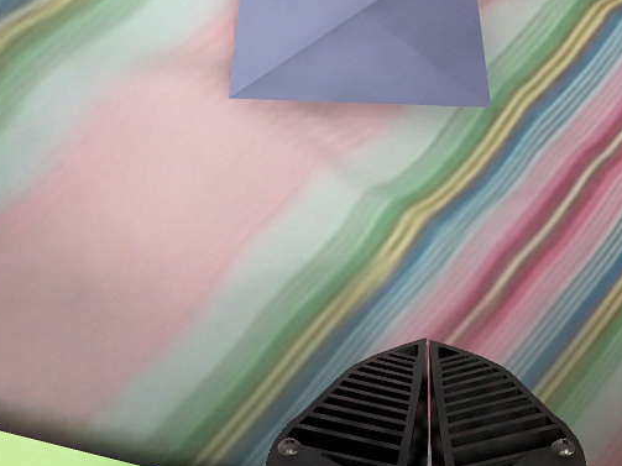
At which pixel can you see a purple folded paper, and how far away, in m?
(312, 37), 0.291 m

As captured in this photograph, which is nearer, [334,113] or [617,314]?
[334,113]

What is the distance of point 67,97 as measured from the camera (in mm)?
268

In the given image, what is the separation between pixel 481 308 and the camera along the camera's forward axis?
29.8cm

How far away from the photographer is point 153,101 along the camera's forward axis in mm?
275

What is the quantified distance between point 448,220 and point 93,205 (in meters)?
0.098

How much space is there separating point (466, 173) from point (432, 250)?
0.027 meters

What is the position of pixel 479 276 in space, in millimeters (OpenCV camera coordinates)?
(49, 13, 299)

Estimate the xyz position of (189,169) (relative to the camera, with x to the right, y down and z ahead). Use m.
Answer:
(-0.031, -0.016, 0.274)

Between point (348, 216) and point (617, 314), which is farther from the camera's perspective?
point (617, 314)

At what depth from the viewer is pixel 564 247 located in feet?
1.020

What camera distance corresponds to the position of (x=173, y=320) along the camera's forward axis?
0.266 m

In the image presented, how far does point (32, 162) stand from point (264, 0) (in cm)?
7.6

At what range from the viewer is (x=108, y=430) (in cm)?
25.7

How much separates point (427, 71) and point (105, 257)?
0.324 ft

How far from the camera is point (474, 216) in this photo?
0.301 meters

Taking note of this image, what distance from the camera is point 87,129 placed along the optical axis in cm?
26.8
